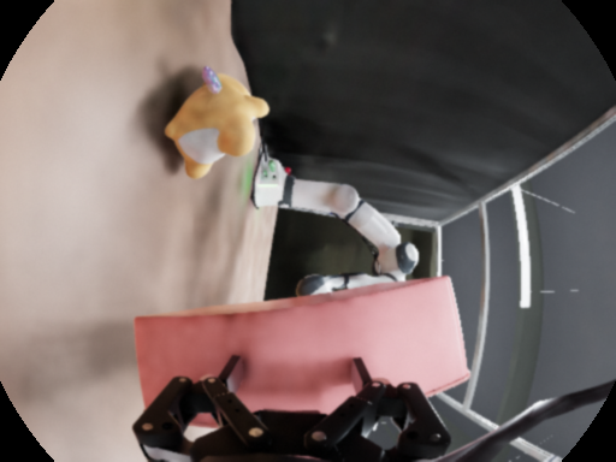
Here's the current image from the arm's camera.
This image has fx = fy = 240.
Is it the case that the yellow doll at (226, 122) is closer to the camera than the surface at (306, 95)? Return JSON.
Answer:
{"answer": true}
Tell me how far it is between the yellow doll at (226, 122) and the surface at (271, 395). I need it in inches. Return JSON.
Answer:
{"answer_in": 12.6}
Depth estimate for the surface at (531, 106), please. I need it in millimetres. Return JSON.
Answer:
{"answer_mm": 428}
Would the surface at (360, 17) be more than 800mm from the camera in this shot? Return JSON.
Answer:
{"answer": false}
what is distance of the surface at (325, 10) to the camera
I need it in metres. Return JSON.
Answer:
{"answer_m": 0.356}
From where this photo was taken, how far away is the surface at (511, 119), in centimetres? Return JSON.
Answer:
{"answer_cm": 51.8}
